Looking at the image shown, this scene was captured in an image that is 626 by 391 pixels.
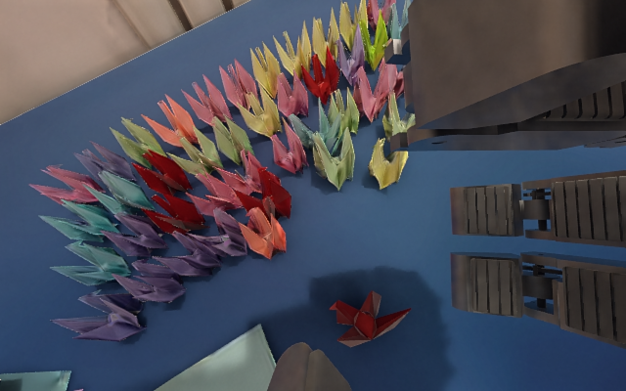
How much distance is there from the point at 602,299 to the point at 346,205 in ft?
0.74

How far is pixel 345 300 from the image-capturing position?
0.27 metres

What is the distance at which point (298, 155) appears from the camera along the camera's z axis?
0.29m

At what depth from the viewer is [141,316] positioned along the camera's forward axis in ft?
0.92

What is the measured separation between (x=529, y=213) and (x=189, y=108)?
407 mm

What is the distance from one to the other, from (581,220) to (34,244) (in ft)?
1.59

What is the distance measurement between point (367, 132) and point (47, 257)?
1.316 feet

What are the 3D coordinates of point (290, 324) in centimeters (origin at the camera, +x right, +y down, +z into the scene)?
(-2.1, 12.1, 26.1)

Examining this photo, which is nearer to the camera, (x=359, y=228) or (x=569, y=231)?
(x=569, y=231)

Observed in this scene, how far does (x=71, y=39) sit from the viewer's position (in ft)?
1.52

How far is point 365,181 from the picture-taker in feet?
1.03

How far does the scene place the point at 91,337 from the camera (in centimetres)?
21.9

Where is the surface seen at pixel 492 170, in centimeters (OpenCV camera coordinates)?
(19.6, -2.7, 30.3)

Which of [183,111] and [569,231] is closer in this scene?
[569,231]

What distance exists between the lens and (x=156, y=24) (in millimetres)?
462

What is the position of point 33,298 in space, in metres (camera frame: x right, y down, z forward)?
(-0.301, 0.111, 0.301)

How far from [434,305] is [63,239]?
1.359 ft

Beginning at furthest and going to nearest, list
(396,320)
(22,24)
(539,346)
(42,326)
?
(22,24) → (42,326) → (539,346) → (396,320)

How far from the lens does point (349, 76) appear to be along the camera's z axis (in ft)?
1.18

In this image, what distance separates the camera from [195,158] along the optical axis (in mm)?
317

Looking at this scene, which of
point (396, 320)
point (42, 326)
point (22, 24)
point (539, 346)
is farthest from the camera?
point (22, 24)

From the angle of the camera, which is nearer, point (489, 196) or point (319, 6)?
point (489, 196)

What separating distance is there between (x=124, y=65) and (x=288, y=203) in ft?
1.28
